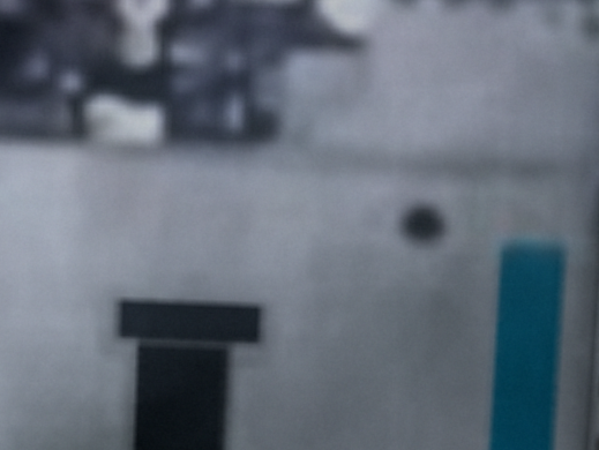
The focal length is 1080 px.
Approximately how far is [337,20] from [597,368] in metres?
0.04

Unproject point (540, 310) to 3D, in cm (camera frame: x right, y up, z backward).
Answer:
(2.3, -0.8, -10.3)

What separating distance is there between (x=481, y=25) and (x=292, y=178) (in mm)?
23

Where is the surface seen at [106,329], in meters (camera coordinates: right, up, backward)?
(-0.018, -0.010, -0.103)

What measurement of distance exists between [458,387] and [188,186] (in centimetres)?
3.2

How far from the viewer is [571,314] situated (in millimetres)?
104

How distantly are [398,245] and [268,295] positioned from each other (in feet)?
0.04

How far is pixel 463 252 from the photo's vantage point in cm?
10.3

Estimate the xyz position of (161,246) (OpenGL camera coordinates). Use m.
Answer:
(-0.013, -0.002, -0.102)

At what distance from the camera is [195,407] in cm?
10.3

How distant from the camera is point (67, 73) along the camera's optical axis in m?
0.10

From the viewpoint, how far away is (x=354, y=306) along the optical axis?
0.338 feet

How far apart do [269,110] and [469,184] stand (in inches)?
0.79

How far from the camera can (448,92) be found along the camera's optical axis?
10.3 centimetres

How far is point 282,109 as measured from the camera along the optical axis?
0.10 metres

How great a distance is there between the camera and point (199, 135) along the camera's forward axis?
4.02 inches

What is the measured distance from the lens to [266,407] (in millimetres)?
103

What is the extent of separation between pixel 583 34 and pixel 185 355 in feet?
0.16
